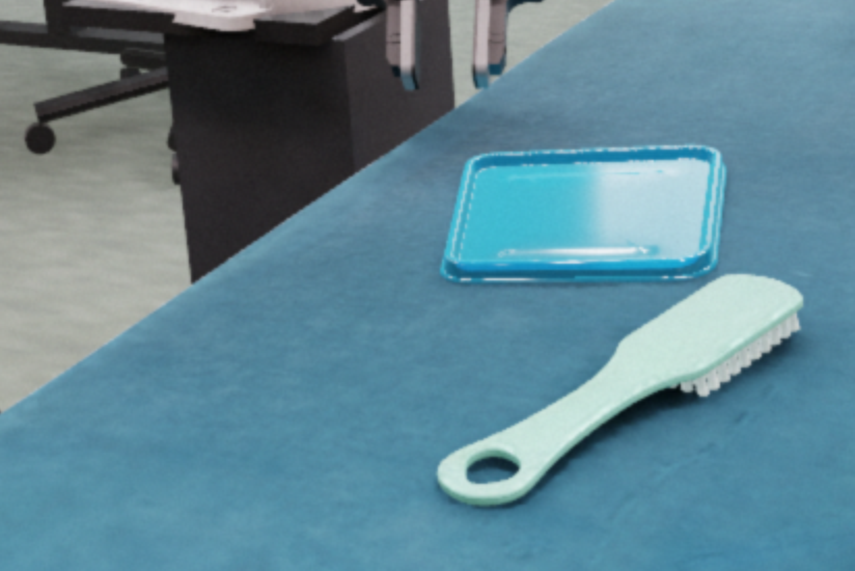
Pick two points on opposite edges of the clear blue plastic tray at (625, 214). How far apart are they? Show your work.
True size ≈ 11.3 cm
Opposite edges: (452, 216), (722, 213)
Apparent size = √((722 - 452)² + (216 - 213)²) = 270 px
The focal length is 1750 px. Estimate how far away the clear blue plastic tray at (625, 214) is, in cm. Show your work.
Depth = focal length × true size / apparent size = 1750 × 11.3 / 270 = 73.2 cm
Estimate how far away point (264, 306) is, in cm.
70.2
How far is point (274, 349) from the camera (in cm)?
66.3
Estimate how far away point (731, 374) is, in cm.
61.1
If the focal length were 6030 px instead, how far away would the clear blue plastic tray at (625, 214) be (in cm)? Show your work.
Depth = focal length × true size / apparent size = 6030 × 11.3 / 270 = 252.4 cm
